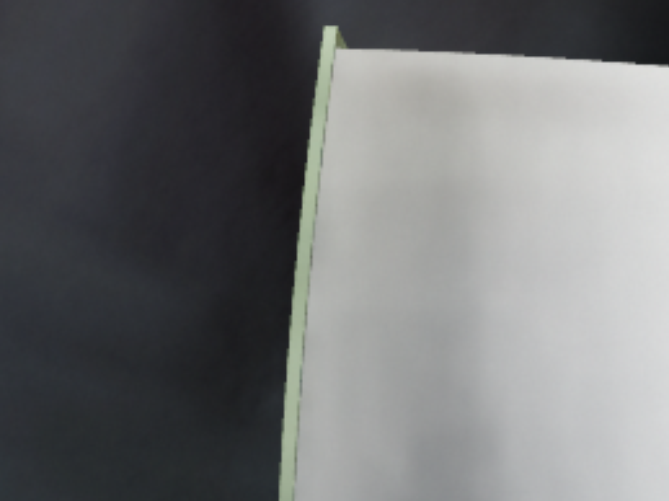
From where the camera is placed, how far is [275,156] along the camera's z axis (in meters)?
0.939

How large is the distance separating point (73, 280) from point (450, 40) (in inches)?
21.55

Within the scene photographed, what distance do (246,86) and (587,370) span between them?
32.04 inches

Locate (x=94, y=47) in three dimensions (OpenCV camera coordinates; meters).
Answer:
(-0.222, -0.179, 0.693)

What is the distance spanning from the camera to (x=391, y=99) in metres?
0.073

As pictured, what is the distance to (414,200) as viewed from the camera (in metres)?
0.071

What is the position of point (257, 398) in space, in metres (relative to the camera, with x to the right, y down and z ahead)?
(-0.111, 0.205, 1.105)

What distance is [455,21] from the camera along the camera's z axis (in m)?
0.968

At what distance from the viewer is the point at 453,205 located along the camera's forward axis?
0.230ft

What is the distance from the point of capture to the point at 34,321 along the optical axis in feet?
2.585

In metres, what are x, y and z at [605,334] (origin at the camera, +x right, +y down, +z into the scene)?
(0.023, 0.007, 0.066)

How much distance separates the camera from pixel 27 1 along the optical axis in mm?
623

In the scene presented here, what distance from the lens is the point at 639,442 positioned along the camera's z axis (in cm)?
6.4

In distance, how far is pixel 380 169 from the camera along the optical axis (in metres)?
0.072

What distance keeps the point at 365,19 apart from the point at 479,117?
862mm
